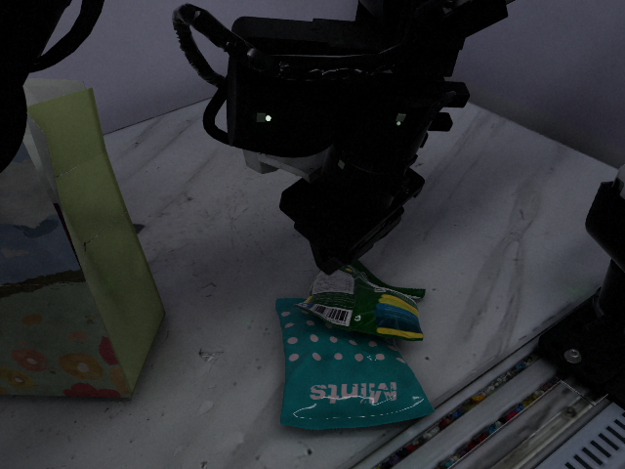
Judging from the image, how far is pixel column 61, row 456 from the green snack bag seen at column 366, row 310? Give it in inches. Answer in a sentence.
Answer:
It's about 11.8 in.
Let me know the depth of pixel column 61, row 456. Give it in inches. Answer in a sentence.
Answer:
That's 19.9 in.
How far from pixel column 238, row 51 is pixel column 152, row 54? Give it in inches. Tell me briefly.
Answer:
About 28.4 in apart.
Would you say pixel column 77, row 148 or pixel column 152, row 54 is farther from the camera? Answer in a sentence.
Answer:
I think pixel column 152, row 54.
